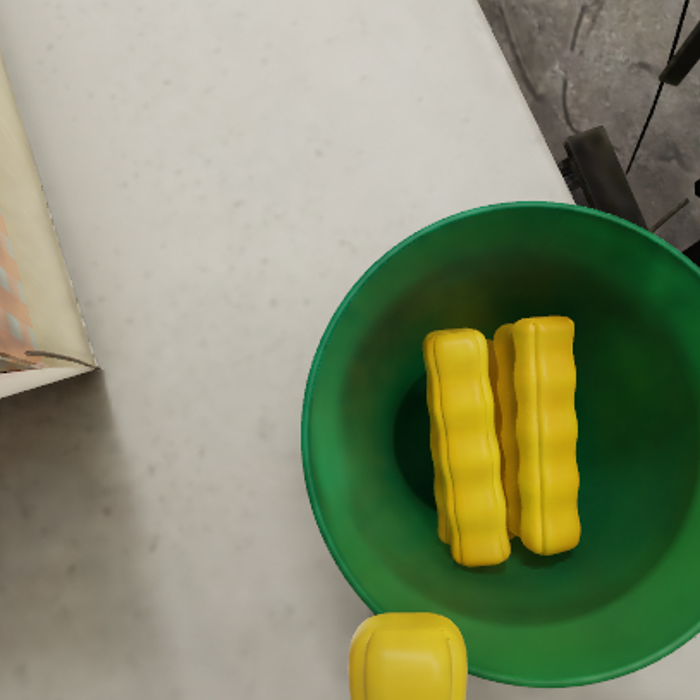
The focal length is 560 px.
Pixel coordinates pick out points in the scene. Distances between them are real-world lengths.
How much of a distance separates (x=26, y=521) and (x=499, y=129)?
0.191 m

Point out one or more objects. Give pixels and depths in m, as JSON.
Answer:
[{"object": "toy fry", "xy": [466, 432], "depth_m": 0.117}]

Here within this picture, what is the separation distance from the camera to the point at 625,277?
0.106m

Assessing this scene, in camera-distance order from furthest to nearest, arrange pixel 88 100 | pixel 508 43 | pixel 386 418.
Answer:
pixel 508 43
pixel 88 100
pixel 386 418

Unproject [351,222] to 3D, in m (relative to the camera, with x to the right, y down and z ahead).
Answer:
(0.001, -0.040, 0.184)

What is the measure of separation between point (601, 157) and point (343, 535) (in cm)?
99.5

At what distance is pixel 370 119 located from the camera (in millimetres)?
189

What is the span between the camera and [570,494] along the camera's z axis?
0.384ft

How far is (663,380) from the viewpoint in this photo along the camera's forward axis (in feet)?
0.369

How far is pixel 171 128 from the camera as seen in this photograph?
19.4 cm

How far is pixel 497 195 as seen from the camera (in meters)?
0.182

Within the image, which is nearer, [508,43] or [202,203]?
[202,203]

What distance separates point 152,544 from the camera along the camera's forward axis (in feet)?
0.560

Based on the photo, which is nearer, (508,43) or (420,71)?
(420,71)

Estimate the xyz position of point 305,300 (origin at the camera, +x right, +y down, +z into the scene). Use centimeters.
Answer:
(-1.3, -1.5, 18.0)

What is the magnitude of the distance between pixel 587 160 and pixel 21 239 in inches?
37.73

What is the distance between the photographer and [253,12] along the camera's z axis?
19.9cm

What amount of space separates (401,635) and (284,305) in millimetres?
133
